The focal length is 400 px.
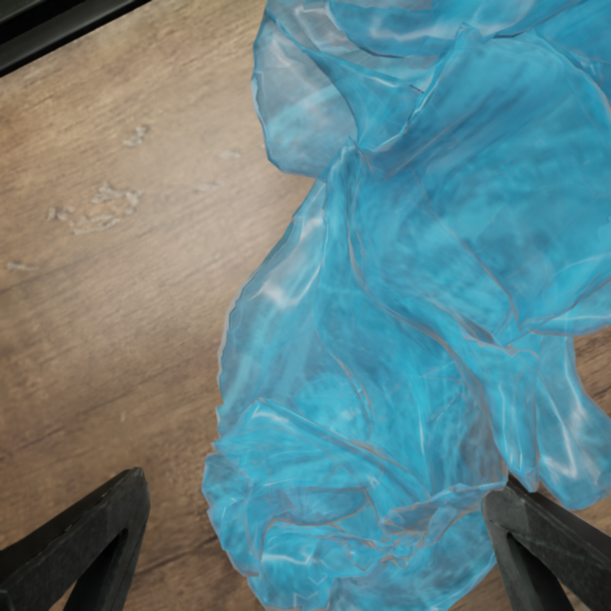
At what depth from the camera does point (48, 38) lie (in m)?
0.16

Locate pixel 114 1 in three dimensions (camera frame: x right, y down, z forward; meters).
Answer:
(-0.076, -0.122, 0.161)

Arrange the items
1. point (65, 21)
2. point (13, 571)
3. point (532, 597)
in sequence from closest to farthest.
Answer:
point (13, 571)
point (532, 597)
point (65, 21)

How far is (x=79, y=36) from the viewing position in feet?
0.53

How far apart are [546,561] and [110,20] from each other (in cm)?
22.7

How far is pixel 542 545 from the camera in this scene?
8.4 cm

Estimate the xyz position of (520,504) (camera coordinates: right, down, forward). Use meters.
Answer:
(0.049, 0.046, 0.092)

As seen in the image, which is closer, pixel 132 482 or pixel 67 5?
pixel 132 482

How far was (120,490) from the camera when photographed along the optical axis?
0.10m

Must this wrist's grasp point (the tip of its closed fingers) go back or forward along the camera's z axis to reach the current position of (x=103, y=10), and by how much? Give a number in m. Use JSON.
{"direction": "forward", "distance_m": 0.049}

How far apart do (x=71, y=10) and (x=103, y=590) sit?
202 mm

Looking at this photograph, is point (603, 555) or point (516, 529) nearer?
point (603, 555)

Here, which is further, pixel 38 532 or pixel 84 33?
pixel 84 33

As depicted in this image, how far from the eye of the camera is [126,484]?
0.10m

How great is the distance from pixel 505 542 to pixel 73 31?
22.8 cm

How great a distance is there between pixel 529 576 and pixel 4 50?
0.25 m

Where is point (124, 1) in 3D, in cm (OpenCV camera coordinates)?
(-7.2, -12.2, 16.0)

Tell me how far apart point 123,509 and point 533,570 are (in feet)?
0.32

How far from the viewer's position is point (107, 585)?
0.09 metres

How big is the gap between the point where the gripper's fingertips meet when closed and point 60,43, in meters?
0.19

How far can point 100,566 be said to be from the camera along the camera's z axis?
0.10m

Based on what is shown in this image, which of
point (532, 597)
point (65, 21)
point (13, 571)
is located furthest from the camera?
point (65, 21)

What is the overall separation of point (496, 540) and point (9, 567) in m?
0.11

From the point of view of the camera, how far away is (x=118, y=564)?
95 mm

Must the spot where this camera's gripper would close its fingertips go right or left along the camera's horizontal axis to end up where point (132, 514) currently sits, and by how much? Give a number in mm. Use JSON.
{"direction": "left", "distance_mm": 47}

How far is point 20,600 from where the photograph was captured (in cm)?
6.4

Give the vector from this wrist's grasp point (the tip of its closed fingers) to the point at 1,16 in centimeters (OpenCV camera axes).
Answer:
(-12.5, -16.7, 5.0)
